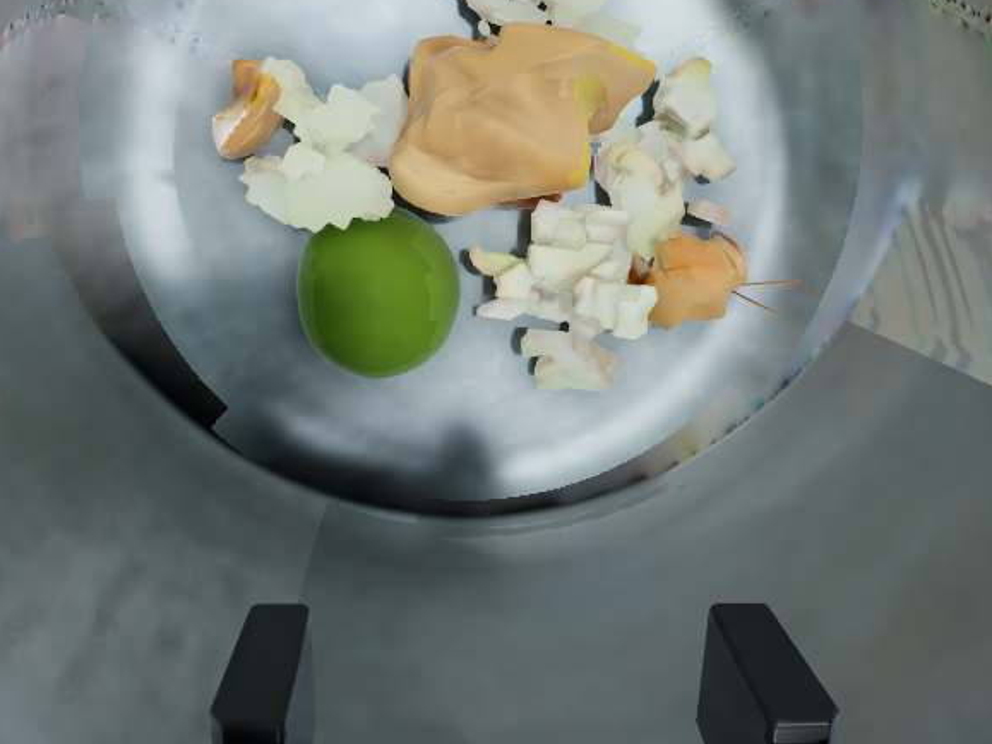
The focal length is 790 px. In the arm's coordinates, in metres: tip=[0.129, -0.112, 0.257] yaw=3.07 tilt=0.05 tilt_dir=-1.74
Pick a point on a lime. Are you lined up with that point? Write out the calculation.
Lime: pixel (370, 302)
Spot straight below the gripper: (460, 339)
Gap right in the image: about -0.026 m
Gap up in the image: about 0.018 m
Image right, in the arm's axes = (cos(yaw), sin(yaw)) = (cos(3.07), sin(3.07)) = (-0.997, 0.072)
Image up, in the arm's axes = (-sin(yaw), cos(yaw)) = (-0.072, -0.997)
Move = gap right * image right + gap up * image up = -0.026 * (-0.997, 0.072) + 0.018 * (-0.072, -0.997) = (0.025, -0.020) m
New position = tip + move = (0.129, -0.112) + (0.025, -0.020) = (0.154, -0.132) m
Length of the move = sqrt(0.025^2 + (-0.020)^2) = 0.032 m
Lined up (within 0.02 m)? 0.032 >= 0.02, so no
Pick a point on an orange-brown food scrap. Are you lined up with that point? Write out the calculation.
Orange-brown food scrap: pixel (242, 138)
Spot straight below the gripper: (460, 339)
Gap right in the image: about -0.062 m
Gap up in the image: about 0.064 m
Image right, in the arm's axes = (cos(yaw), sin(yaw)) = (cos(3.07), sin(3.07)) = (-0.997, 0.072)
Image up, in the arm's axes = (-sin(yaw), cos(yaw)) = (-0.072, -0.997)
Move = gap right * image right + gap up * image up = -0.062 * (-0.997, 0.072) + 0.064 * (-0.072, -0.997) = (0.057, -0.068) m
New position = tip + move = (0.129, -0.112) + (0.057, -0.068) = (0.186, -0.180) m
Length of the move = sqrt(0.057^2 + (-0.068)^2) = 0.089 m
Lined up (within 0.02 m)? 0.089 >= 0.02, so no
